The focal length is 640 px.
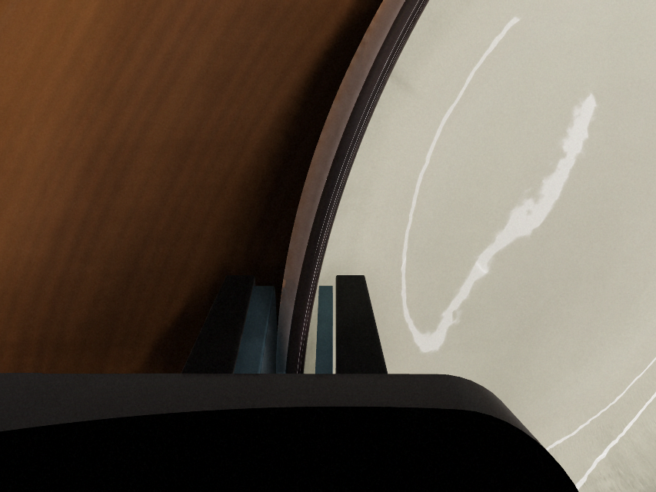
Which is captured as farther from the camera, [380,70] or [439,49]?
[439,49]

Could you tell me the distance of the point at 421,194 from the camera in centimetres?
11.4

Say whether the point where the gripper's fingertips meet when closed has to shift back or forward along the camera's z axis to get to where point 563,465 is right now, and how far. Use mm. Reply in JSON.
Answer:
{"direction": "forward", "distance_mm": 74}

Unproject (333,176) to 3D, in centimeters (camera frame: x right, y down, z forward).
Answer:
(0.1, -0.8, 7.1)

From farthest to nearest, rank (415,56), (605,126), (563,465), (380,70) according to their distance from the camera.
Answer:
1. (563,465)
2. (605,126)
3. (415,56)
4. (380,70)

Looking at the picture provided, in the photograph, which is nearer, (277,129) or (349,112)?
(349,112)

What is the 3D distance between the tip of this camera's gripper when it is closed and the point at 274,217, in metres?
0.030

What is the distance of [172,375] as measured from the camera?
2.1cm

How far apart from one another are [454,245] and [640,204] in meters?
0.054

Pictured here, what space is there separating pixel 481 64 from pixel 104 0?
2.37 inches

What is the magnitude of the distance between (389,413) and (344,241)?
8.3cm

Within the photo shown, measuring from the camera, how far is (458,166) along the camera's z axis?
0.378 feet

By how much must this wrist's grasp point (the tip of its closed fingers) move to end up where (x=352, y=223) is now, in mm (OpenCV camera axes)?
(9, -22, 6)

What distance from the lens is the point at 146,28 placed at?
94mm

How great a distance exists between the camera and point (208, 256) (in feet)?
0.373

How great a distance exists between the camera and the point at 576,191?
133mm

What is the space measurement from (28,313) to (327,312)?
0.162ft

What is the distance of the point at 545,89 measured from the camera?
118 mm

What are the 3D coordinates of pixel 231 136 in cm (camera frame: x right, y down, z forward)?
(-1.6, -1.8, 10.7)

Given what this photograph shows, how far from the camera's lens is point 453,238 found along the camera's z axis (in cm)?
12.1

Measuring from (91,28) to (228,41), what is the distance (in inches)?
0.80

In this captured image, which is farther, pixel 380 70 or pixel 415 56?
pixel 415 56

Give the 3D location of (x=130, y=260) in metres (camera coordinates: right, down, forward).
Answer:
(-0.033, 0.002, 0.107)

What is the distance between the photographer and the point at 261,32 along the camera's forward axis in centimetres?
10.3

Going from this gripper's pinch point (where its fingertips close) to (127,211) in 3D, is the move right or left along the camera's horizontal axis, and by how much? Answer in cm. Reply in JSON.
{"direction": "left", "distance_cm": 2.7}

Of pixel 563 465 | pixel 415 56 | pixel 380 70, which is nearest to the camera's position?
pixel 380 70

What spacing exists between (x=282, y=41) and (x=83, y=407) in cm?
9.6
